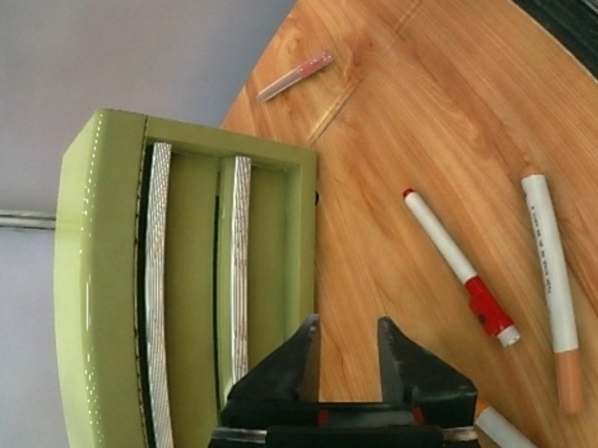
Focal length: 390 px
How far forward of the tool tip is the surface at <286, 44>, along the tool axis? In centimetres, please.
About 22.8 centimetres

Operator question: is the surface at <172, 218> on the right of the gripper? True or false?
False

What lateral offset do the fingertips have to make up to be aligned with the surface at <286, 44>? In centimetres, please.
6.9 centimetres left

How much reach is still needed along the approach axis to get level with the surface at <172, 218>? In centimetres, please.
About 7.0 centimetres

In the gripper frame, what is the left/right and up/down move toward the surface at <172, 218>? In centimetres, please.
12.5 centimetres left; 5.9 centimetres up

